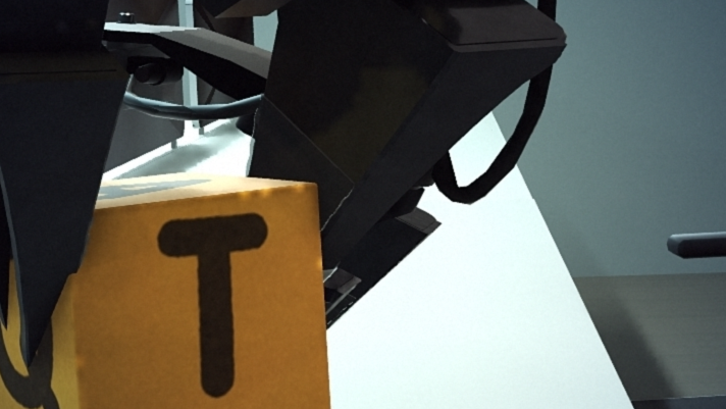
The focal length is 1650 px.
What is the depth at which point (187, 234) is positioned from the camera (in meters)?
0.281

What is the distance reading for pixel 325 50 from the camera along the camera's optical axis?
0.296 meters

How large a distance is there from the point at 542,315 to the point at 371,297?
0.646ft

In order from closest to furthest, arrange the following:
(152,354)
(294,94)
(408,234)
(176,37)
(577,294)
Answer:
(152,354) → (294,94) → (176,37) → (408,234) → (577,294)

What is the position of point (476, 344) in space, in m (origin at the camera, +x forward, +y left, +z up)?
(1.323, -0.091, -0.112)

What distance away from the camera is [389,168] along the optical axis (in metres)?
0.288

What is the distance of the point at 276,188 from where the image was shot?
0.955 feet

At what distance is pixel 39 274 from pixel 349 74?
65 mm

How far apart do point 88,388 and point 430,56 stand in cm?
7.9

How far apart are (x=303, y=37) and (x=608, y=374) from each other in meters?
0.924

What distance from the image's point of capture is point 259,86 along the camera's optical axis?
0.513 metres

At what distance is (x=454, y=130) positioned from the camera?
287mm

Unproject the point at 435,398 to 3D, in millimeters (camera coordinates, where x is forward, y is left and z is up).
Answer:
(1142, -50, -134)

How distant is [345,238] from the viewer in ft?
0.985

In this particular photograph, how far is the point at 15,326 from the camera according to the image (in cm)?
29.1

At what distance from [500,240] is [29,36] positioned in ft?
5.583

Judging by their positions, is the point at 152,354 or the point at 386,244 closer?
the point at 152,354

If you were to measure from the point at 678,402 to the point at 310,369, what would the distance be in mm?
1913

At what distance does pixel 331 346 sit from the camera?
4.391ft

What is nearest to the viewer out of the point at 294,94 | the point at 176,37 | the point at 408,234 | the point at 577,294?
the point at 294,94

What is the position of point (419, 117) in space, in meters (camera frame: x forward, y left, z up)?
(0.279, -0.010, 0.015)

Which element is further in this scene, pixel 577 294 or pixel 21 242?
pixel 577 294

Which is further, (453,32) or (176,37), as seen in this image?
(176,37)
